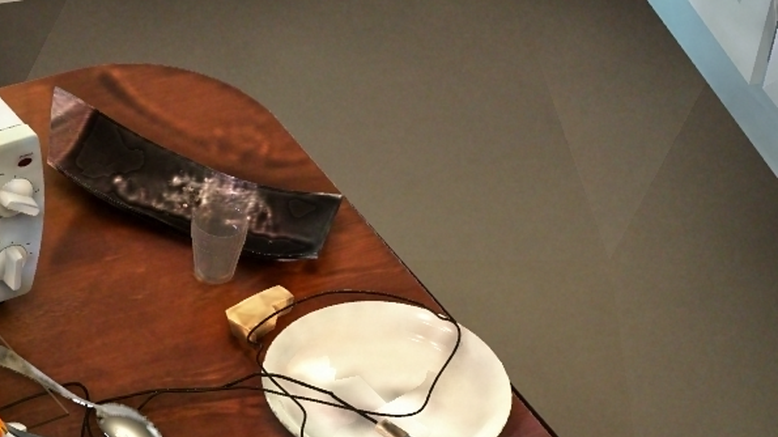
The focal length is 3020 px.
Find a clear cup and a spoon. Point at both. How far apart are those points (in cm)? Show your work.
Clear cup: at (216, 263), depth: about 276.7 cm
Spoon: at (118, 424), depth: about 261.1 cm
Offset in the image plane: about 16.3 cm
Depth offset = 276.7 - 261.1 = 15.6 cm
Total distance = sqrt(offset in the image plane^2 + depth offset^2) = sqrt(16.3^2 + 15.6^2) = 22.6 cm
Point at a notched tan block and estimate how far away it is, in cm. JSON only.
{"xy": [279, 296], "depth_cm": 275.0}
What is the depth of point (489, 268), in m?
4.106
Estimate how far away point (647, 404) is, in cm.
392.5
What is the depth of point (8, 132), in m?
2.598
